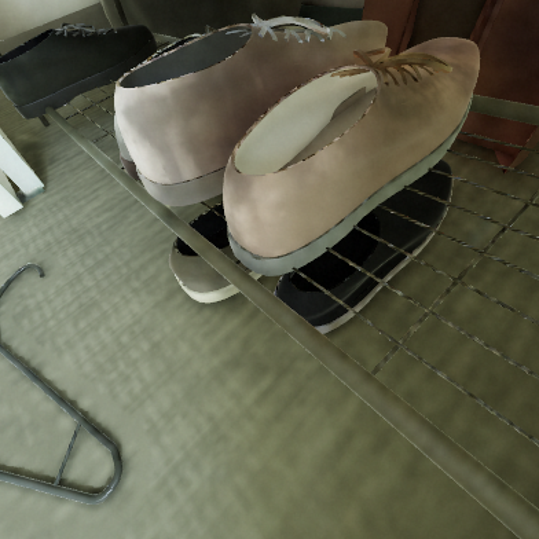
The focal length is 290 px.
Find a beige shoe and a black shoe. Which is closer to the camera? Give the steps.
Beige shoe: at (294, 193), depth ≈ 14.8 cm
Black shoe: at (58, 51), depth ≈ 44.0 cm
Depths: 14.8 < 44.0
Answer: beige shoe
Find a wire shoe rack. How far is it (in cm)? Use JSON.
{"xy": [523, 512], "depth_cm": 10.7}
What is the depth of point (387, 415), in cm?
13.5
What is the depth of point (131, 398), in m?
0.278
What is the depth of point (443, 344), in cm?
25.7
